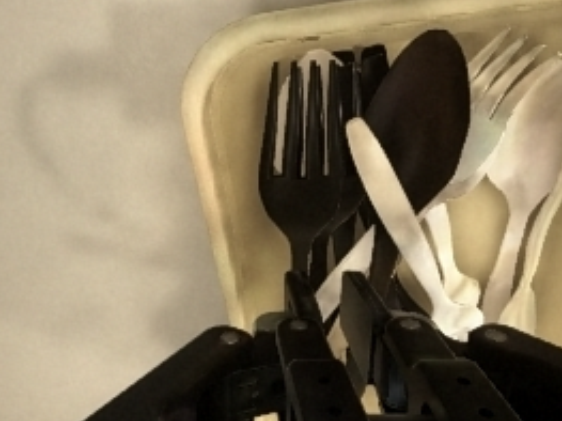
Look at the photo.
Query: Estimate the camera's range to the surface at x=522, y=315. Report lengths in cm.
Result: 22.3 cm.
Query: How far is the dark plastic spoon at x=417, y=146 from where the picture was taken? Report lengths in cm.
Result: 17.4 cm.
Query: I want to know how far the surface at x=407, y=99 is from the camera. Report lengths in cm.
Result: 16.2 cm.
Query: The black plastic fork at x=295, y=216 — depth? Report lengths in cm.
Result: 17.1 cm.
